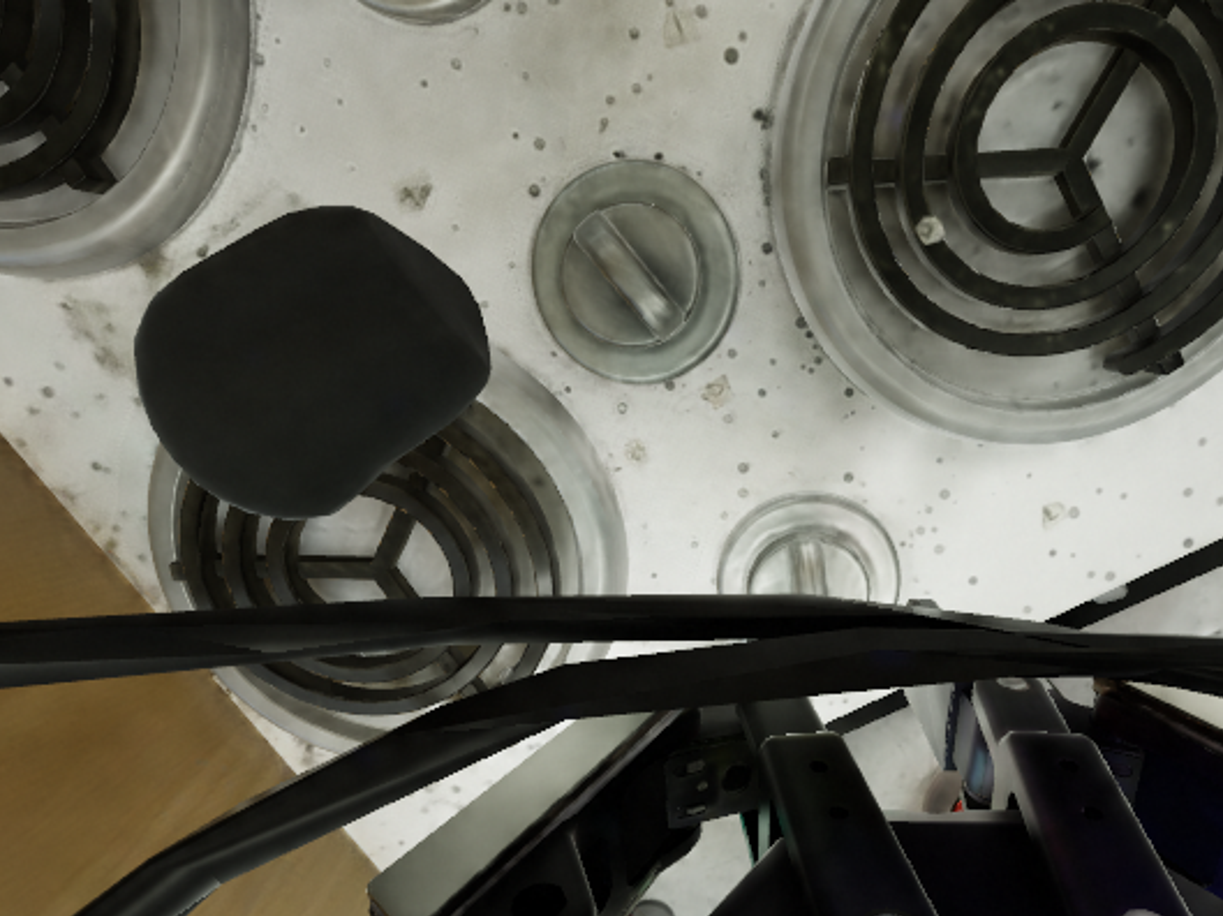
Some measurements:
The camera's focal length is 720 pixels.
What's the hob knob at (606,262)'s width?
3.4 centimetres

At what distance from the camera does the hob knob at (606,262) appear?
16.8 centimetres

